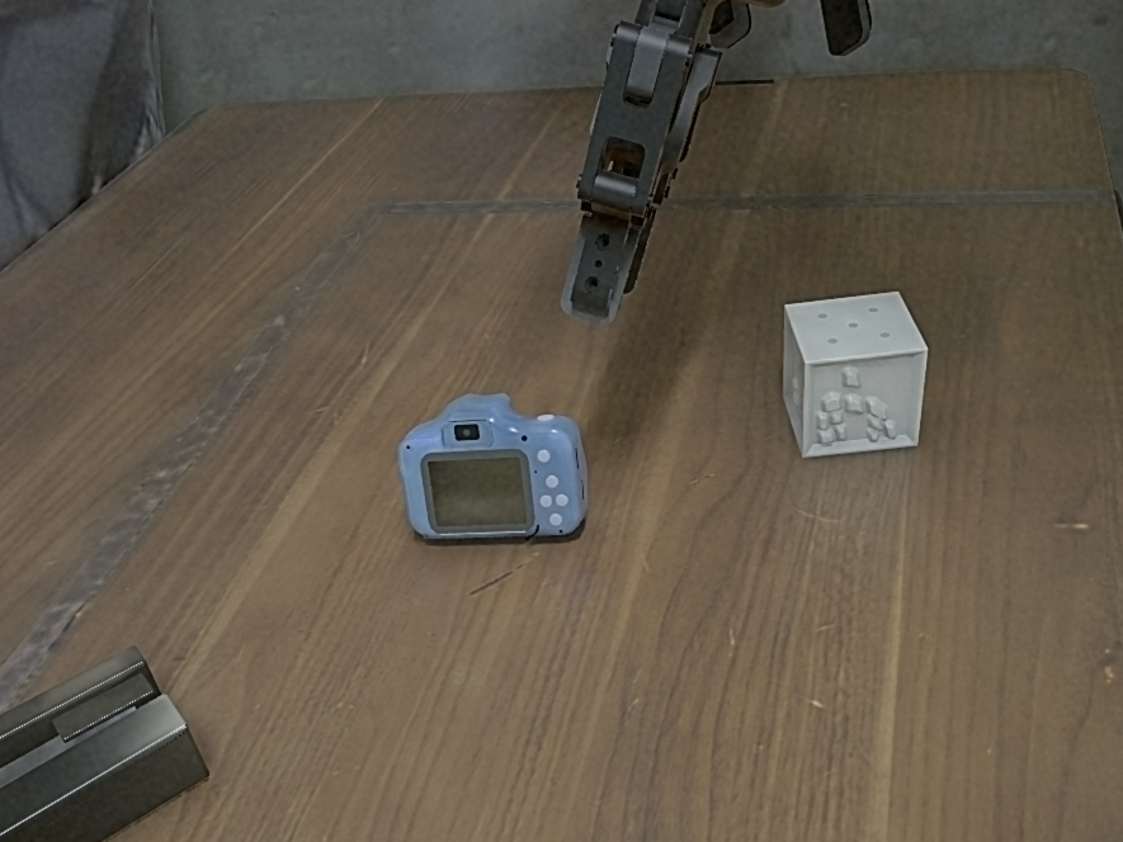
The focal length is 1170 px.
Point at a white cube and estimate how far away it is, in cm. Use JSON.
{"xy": [864, 402], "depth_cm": 52.9}
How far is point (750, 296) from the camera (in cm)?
66.9
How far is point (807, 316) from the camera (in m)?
0.54
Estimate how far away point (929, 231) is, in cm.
69.8
